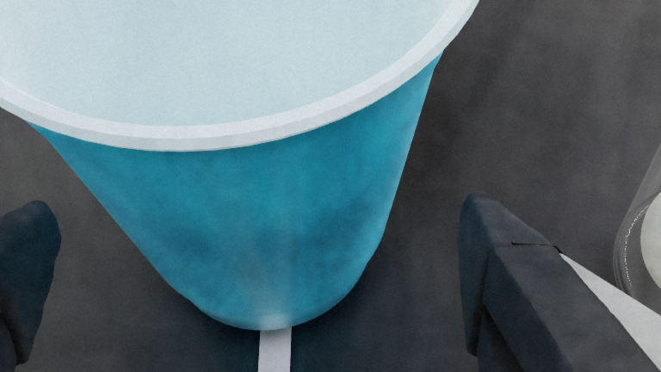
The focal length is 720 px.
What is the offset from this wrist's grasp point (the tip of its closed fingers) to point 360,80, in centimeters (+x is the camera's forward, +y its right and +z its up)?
(4.1, 2.3, 3.2)

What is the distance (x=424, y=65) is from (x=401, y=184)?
0.422ft

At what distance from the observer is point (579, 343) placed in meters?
0.090

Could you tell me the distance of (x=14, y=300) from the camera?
0.126 metres

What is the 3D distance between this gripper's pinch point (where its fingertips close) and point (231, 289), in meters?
0.025

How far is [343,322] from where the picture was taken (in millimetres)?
205

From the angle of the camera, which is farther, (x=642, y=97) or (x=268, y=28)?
(x=642, y=97)

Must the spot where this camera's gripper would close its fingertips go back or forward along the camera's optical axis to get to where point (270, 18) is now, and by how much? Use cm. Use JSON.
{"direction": "forward", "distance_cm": 3.7}

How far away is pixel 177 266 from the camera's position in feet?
0.505

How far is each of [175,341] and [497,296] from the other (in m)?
0.114

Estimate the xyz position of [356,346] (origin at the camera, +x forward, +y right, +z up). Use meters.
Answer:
(0.201, 0.007, -0.045)

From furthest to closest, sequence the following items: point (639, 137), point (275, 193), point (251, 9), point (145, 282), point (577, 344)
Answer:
point (639, 137) > point (145, 282) > point (251, 9) > point (275, 193) > point (577, 344)

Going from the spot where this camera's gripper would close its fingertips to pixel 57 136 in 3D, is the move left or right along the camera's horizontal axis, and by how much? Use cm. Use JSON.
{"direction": "left", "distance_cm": 2.6}

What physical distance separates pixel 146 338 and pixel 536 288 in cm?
13.0

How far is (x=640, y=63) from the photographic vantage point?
25.4cm

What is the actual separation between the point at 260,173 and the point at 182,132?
0.060 feet

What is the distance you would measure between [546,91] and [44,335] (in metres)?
0.177

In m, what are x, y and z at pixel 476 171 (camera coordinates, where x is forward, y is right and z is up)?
(0.231, 0.047, 0.005)

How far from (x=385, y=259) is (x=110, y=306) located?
0.265 feet

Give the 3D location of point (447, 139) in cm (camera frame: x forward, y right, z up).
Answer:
(23.7, 3.9, 1.5)

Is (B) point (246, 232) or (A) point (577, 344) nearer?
(A) point (577, 344)

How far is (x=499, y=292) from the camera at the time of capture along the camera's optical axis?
0.115 meters

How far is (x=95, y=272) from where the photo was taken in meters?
0.213

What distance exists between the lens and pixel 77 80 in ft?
0.515

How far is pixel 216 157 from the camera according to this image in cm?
10.2

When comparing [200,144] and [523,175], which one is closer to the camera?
[200,144]

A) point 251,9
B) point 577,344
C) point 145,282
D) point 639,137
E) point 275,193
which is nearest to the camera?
point 577,344
